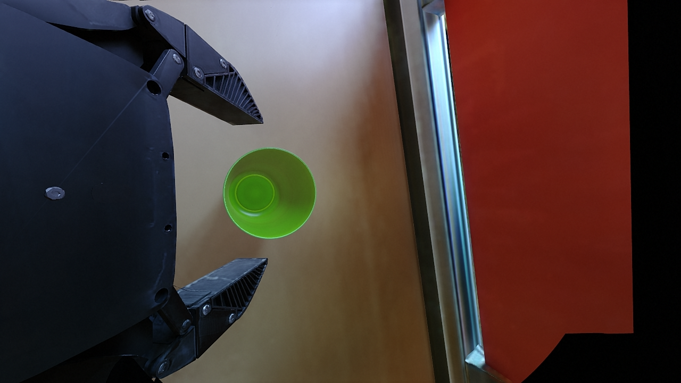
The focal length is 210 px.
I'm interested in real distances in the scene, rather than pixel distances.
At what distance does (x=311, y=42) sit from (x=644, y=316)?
356 millimetres

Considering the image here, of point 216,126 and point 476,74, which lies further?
point 476,74

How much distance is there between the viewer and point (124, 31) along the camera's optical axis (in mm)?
80

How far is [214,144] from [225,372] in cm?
25.2

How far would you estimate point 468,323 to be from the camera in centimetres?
41.2

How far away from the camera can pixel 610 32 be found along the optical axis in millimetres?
213

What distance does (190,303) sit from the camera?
99mm

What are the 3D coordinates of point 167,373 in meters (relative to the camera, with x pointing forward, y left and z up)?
(0.083, 0.069, -0.073)

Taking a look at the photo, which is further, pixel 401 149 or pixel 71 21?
pixel 401 149

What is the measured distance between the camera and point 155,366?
0.080 m

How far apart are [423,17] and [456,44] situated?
2.88 inches

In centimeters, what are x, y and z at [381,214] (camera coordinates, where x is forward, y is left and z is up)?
(35.9, -7.0, -4.0)

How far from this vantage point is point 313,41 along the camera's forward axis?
292 millimetres

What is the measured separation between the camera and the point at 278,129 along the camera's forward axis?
0.867 feet

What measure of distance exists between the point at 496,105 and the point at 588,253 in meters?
0.220

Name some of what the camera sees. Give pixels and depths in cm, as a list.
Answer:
- green plastic cup (283, 185): 24.9 cm

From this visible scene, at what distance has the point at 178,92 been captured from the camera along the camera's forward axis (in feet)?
0.358

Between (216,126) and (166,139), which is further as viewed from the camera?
(216,126)
